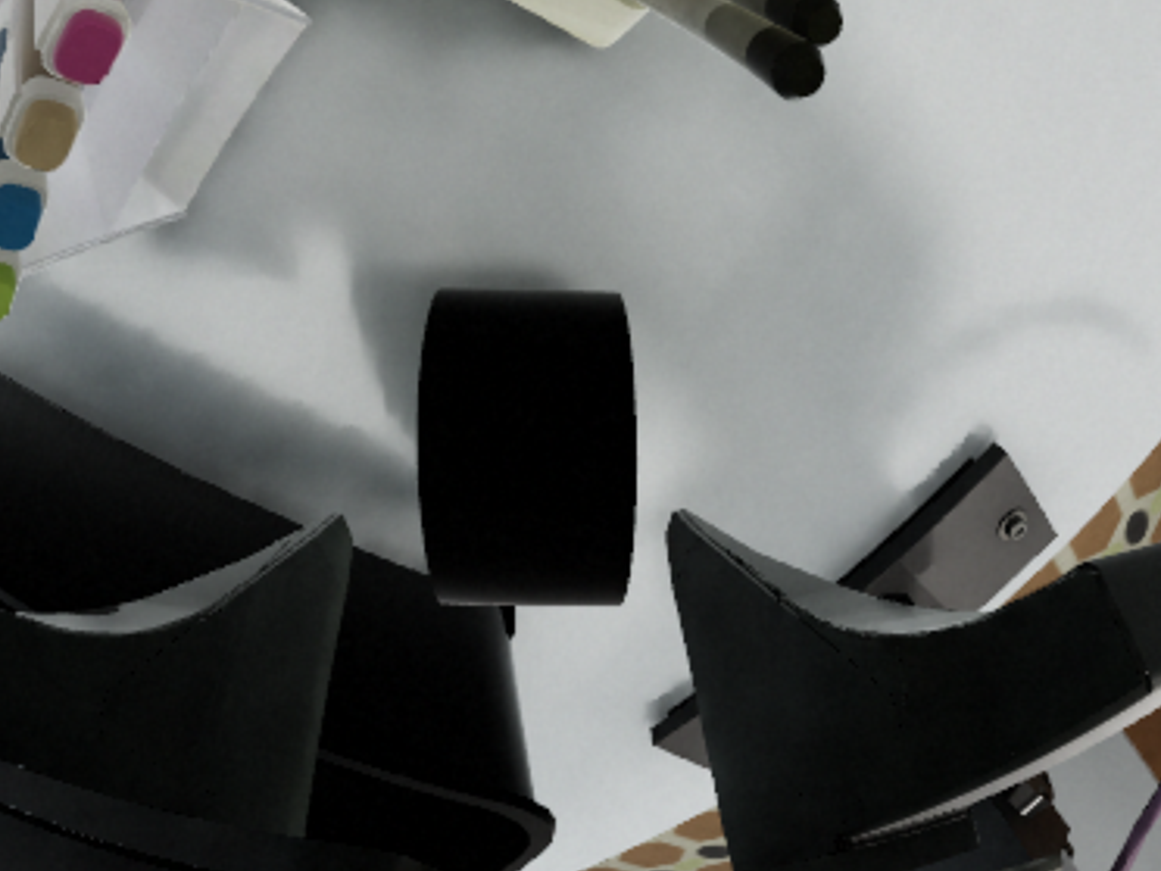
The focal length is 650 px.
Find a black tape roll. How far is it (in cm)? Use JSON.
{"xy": [560, 482], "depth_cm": 14.0}
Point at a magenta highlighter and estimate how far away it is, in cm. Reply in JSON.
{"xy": [85, 20], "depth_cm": 6.9}
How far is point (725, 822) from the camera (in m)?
0.099
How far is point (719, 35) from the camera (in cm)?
8.0
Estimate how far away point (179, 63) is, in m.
0.138
